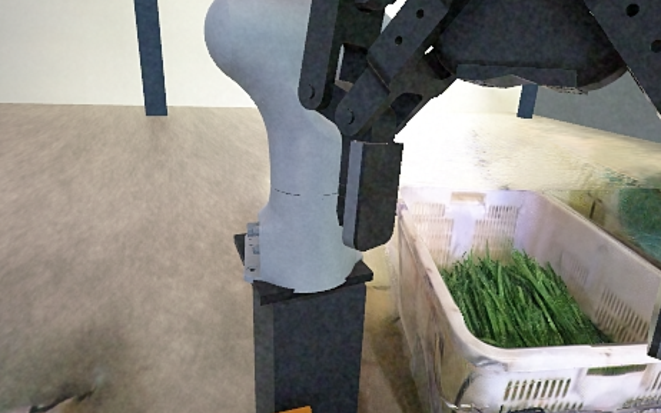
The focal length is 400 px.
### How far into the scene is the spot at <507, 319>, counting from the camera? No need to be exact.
76 centimeters

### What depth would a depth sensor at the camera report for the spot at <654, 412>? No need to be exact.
53 centimeters

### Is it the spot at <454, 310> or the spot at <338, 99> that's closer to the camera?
the spot at <338, 99>

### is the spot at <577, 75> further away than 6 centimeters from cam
yes

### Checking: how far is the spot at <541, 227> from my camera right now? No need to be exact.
104 centimeters

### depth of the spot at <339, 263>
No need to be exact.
61 centimeters

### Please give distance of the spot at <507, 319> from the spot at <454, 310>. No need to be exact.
27 centimeters

